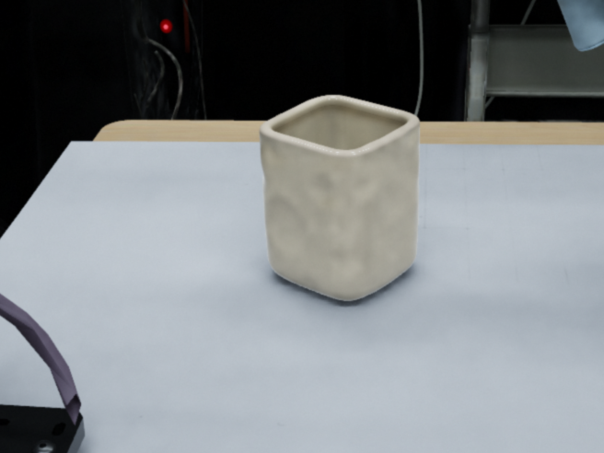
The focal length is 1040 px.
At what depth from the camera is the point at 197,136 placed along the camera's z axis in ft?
3.162

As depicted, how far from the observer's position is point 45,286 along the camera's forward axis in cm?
68.9

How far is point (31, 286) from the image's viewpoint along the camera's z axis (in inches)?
27.16

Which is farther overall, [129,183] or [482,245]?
[129,183]

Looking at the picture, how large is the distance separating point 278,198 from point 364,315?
9.0cm

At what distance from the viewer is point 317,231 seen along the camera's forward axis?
63.8 centimetres

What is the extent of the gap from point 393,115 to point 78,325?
23.8 cm

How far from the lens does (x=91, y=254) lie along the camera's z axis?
0.728 meters

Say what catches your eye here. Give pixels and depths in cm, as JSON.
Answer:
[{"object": "beige square cup", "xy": [371, 187], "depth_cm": 62.1}]

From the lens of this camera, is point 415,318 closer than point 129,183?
Yes

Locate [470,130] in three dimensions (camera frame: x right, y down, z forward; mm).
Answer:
(153, -87, 954)

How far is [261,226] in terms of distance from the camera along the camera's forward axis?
29.84 inches

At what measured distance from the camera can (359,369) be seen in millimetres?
595

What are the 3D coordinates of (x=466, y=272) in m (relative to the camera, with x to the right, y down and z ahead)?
(0.108, 0.030, 0.690)

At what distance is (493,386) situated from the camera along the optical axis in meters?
0.578

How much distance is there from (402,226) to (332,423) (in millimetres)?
157

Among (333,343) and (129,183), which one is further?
(129,183)

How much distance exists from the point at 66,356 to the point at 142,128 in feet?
1.347
